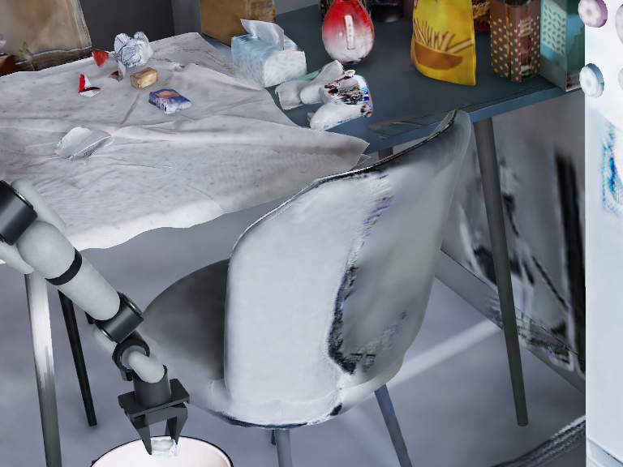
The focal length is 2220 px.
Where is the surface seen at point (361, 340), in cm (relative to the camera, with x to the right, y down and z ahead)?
(8.5, 18.1, 376.8)

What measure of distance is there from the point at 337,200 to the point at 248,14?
860 millimetres

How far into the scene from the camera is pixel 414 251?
3.74 metres

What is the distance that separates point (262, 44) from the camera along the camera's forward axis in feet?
13.71

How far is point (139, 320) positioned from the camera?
3.41m

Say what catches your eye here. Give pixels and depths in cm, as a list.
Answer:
- crumpled tissue (169,447): 354.9 cm
- grey chair (311,347): 370.2 cm
- light blue tissue pack (285,59): 413.5 cm
- yellow snack bag (453,38): 407.5 cm

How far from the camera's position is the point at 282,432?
3.82 metres

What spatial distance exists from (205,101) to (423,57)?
414mm

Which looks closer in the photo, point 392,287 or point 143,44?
point 392,287

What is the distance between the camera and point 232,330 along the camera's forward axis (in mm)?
3679

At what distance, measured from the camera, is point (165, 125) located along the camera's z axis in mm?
4023

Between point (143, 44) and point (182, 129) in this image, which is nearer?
point (182, 129)

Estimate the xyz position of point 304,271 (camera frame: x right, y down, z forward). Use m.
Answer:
(-0.011, 0.061, 3.599)

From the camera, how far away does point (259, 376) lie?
3.74 metres

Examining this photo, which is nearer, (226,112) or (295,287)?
(295,287)

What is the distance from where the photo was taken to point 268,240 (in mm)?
3543

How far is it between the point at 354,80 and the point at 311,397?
0.61m

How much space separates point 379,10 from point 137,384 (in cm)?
119.2
